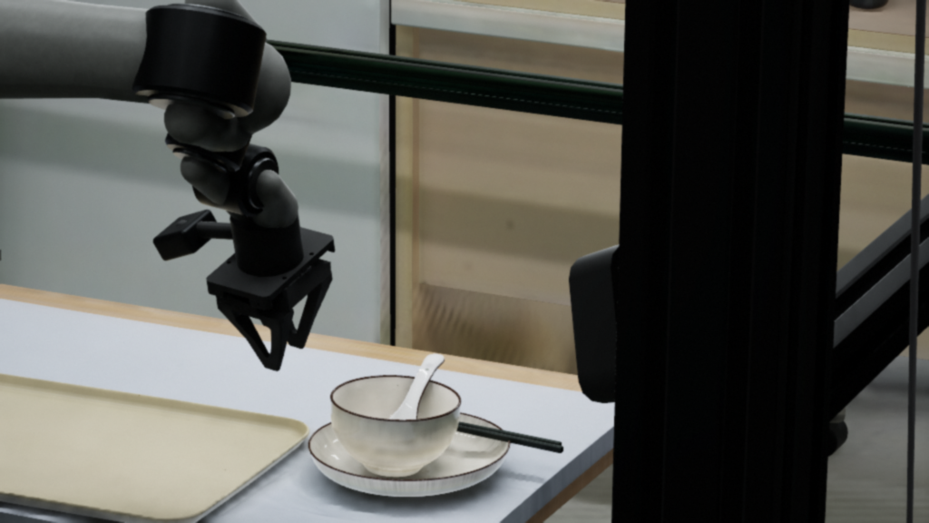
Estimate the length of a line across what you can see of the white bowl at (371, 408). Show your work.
Physical span ≈ 11.1 cm
Opposite edges: (332, 425), (458, 425)
Apparent span = 458 − 332 = 126 px
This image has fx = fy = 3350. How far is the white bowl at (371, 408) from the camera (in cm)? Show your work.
Depth = focal length × physical span / apparent span = 3350 × 11.1 / 126 = 295.1 cm
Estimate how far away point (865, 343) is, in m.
1.743
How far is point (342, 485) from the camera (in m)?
2.938
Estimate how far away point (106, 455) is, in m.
3.029
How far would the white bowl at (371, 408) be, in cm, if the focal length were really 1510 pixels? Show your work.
Depth = focal length × physical span / apparent span = 1510 × 11.1 / 126 = 133.0 cm
